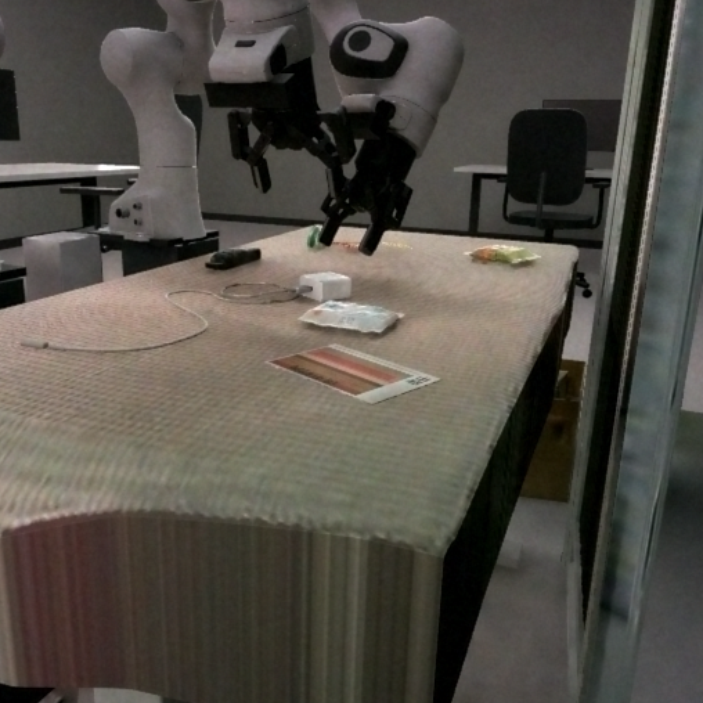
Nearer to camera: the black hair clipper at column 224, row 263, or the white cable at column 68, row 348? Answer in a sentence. The white cable sits closer.
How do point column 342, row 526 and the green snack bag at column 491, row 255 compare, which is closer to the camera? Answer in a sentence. That's point column 342, row 526.
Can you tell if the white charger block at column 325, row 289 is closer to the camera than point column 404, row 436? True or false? False
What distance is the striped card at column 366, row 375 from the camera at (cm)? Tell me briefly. 62.3 cm.
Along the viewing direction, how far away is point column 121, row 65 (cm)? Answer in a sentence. It's about 118.8 cm away.
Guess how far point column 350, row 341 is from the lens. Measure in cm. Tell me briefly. Approximately 73.0 cm.
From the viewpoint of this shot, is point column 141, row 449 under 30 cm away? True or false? False
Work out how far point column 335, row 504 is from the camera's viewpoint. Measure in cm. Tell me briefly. Close to 41.2 cm.
